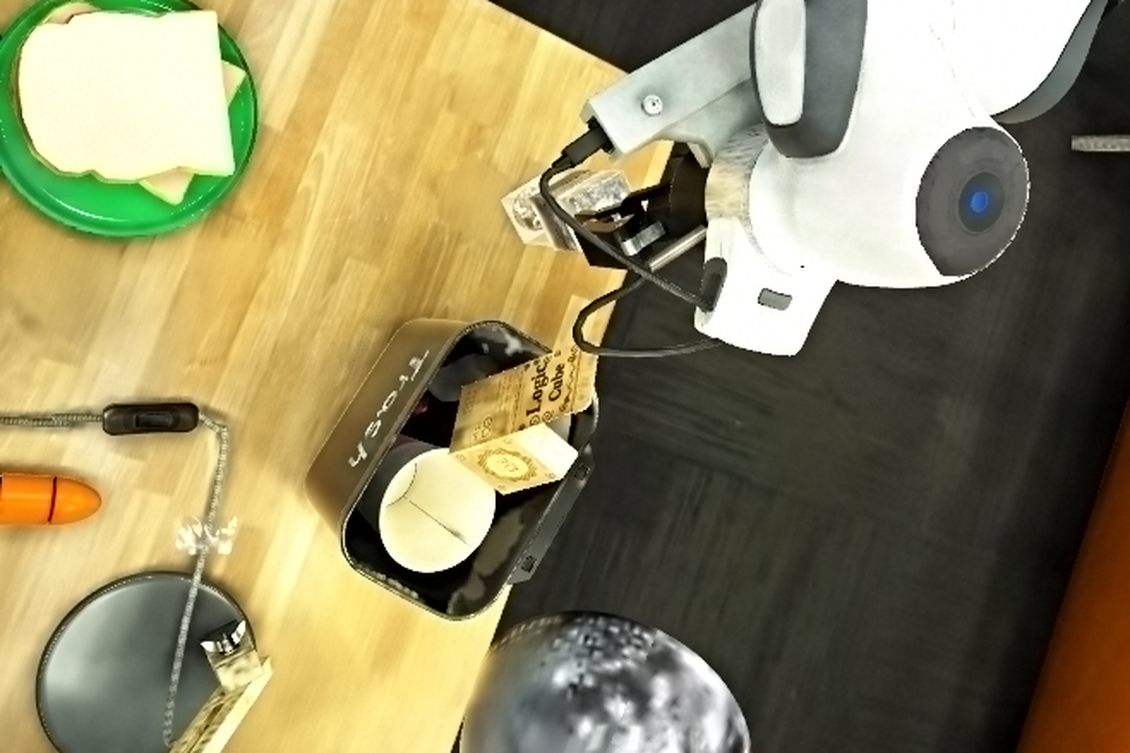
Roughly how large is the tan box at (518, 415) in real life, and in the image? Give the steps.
True size ~ 8.0 cm
Opposite edges: (459, 402), (569, 426)
Size in pixels = sqrt((569 - 459)**2 + (426 - 402)**2) = 113 px
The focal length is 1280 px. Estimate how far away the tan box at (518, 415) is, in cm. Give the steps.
Distance = focal length * true size / size in pixels = 1280 * 8.0 / 113 = 90.6 cm
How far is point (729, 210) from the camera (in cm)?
70.1
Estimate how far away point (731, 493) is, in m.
2.02
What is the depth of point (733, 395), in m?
2.01
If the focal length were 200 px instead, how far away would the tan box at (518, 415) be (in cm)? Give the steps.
Distance = focal length * true size / size in pixels = 200 * 8.0 / 113 = 14.2 cm
